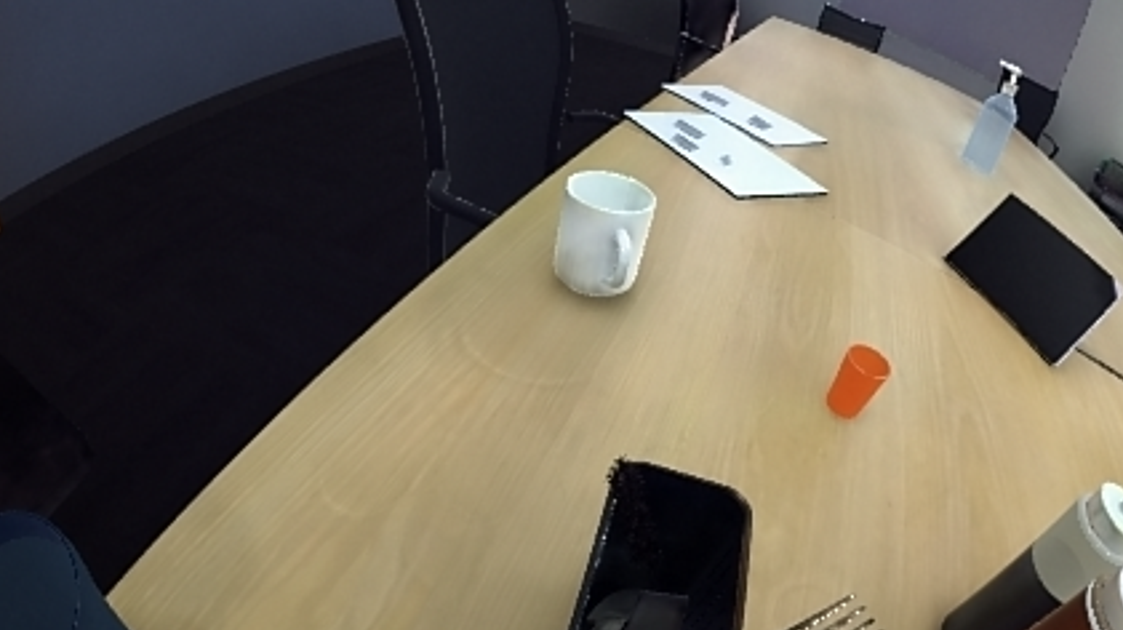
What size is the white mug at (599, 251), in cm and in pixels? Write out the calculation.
True size ~ 11.5 cm
Edge pixels: (590, 296), (615, 173)
Apparent size = sqrt((615 - 590)**2 + (296 - 173)**2) = 126 px
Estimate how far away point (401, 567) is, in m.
0.302
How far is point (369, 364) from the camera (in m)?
0.414
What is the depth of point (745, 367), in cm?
48.9
